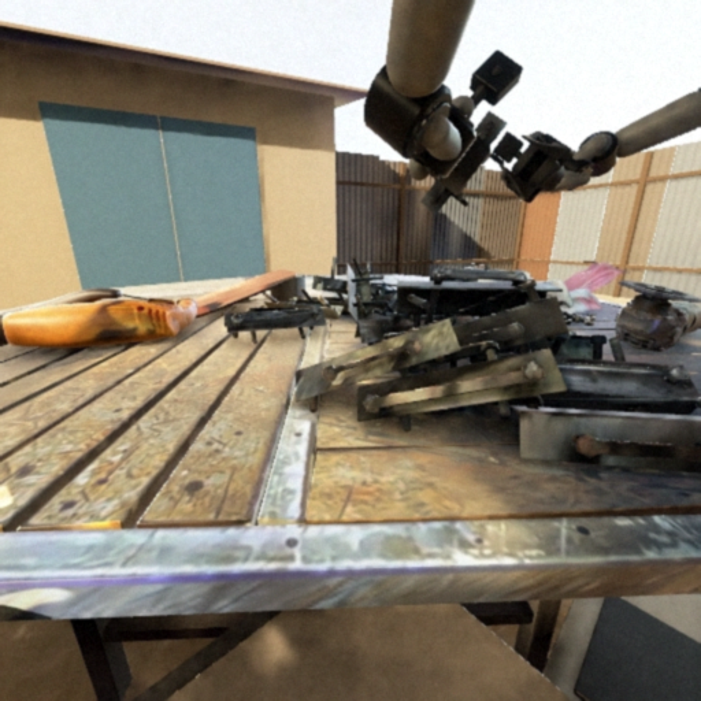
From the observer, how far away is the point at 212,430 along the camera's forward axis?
27.6 cm

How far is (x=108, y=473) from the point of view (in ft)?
0.742

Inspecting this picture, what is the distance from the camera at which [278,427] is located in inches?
11.07

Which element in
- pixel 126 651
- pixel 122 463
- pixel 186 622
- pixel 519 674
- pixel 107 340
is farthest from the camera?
pixel 126 651

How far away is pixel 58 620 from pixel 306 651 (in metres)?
0.798

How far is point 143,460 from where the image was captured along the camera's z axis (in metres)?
0.239

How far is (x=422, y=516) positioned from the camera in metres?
0.190

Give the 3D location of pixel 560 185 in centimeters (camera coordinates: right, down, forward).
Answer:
(40.1, -31.5, 66.2)

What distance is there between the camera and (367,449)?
251 millimetres

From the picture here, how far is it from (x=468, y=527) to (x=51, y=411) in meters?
0.353

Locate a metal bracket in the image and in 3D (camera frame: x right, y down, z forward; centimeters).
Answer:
(511, 379), at (11.2, 2.0, 24.1)

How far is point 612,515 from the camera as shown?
0.645ft

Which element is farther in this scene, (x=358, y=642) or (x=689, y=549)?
(x=358, y=642)

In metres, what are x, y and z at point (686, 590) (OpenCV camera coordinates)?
(0.166, 0.119, 0.171)

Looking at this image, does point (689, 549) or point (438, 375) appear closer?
point (689, 549)

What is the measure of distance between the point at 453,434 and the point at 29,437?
0.328m

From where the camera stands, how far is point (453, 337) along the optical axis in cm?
28.8

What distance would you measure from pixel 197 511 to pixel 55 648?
34.59 inches
